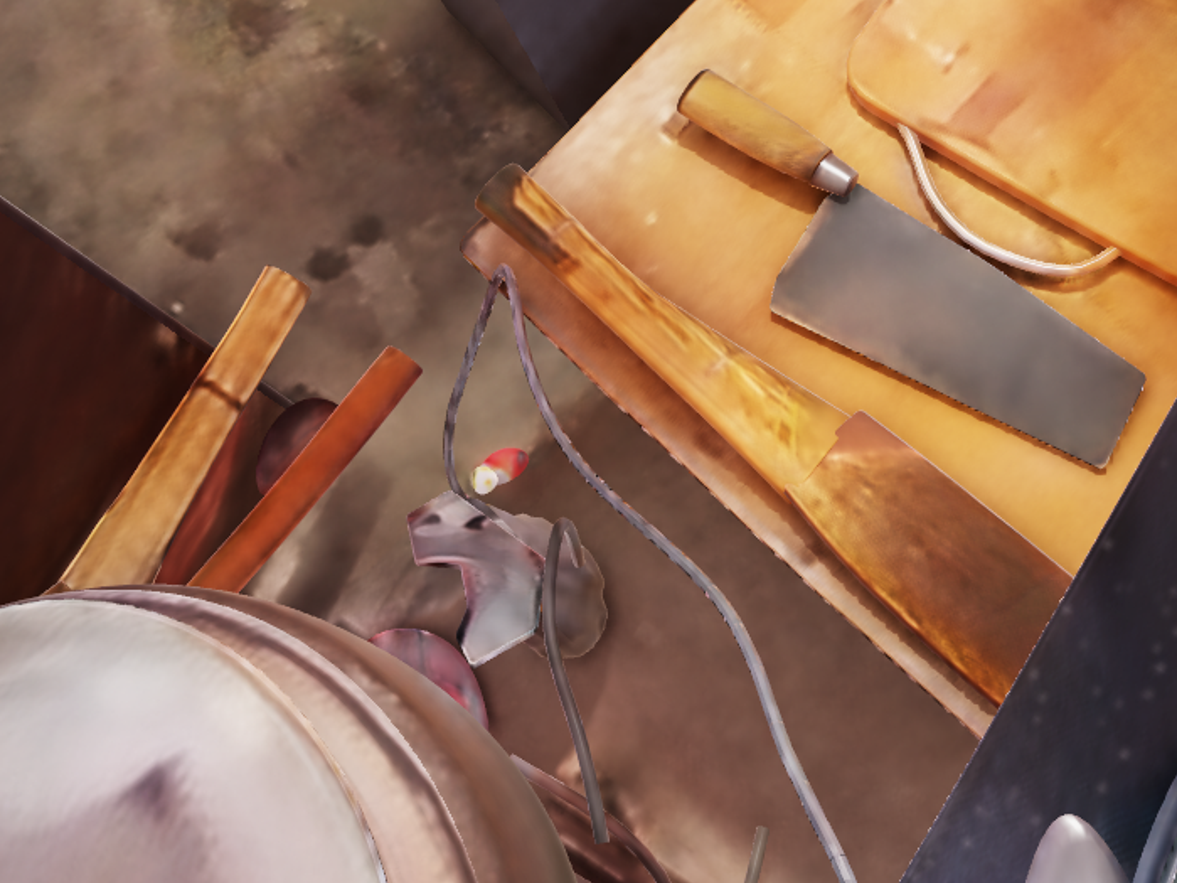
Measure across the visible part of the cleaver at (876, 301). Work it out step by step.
Physical size ≈ 7.1 cm
Edges: (845, 346), (931, 227)
Size in pixels = √((931 − 845)² + (346 − 227)²) = 147 px
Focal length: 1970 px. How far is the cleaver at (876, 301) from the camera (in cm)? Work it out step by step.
Distance from the camera = focal length × physical size / size in pixels = 1970 × 7.1 / 147 = 95.1 cm
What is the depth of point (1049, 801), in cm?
64.2
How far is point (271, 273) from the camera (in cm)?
105.7
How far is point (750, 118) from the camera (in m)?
0.970
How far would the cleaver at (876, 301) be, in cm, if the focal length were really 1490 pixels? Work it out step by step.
Distance from the camera = focal length × physical size / size in pixels = 1490 × 7.1 / 147 = 72.0 cm
